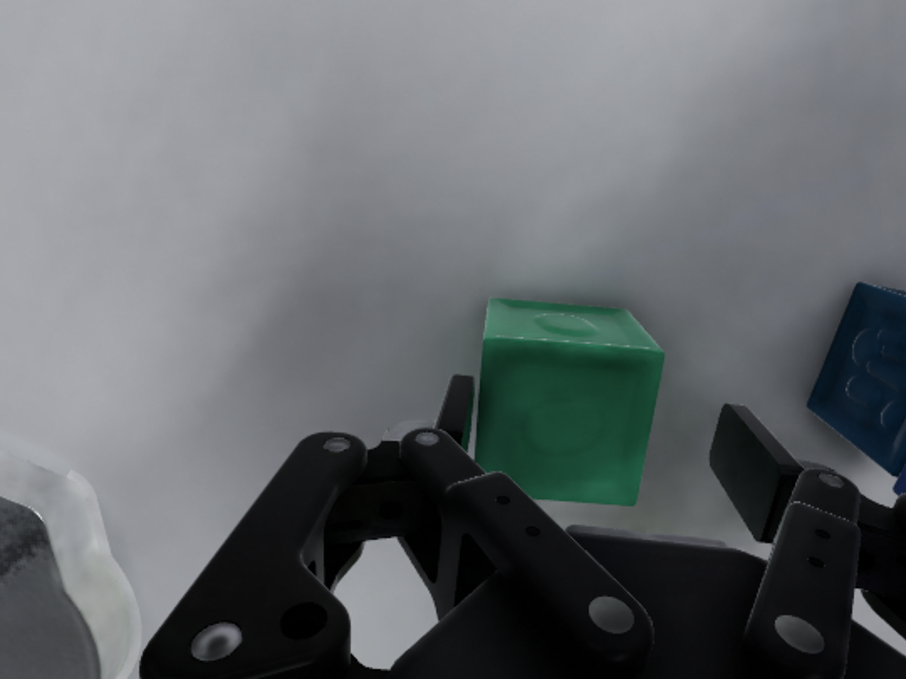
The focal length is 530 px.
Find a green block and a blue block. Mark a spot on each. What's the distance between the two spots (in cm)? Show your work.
Green block: pixel (598, 421), depth ≈ 16.3 cm
Blue block: pixel (881, 398), depth ≈ 18.2 cm
Gap in the image plane ≈ 10.0 cm
Depth gap = 18.2 - 16.3 = 1.9 cm
Straight-line distance = sqrt(gap in the image plane^2 + depth gap^2) = sqrt(10.0^2 + 1.9^2) = 10.2 cm
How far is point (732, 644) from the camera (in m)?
0.076
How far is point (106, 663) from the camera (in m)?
0.244
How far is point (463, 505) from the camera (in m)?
0.092
